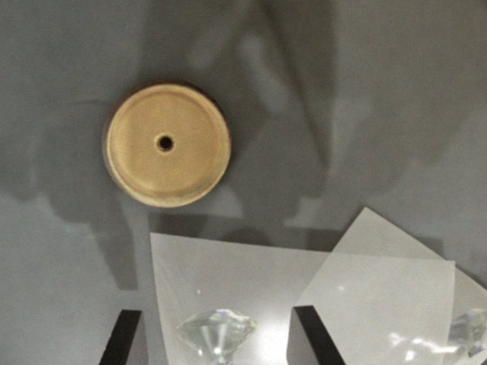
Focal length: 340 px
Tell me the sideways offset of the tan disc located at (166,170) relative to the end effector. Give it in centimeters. left by 1.6
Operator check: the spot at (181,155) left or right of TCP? left
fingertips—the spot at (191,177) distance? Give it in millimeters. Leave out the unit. 51
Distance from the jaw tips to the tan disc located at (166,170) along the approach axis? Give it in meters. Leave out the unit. 0.013
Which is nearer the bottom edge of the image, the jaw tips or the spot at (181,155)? the jaw tips
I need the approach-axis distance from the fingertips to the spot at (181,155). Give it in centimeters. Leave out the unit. 1.3
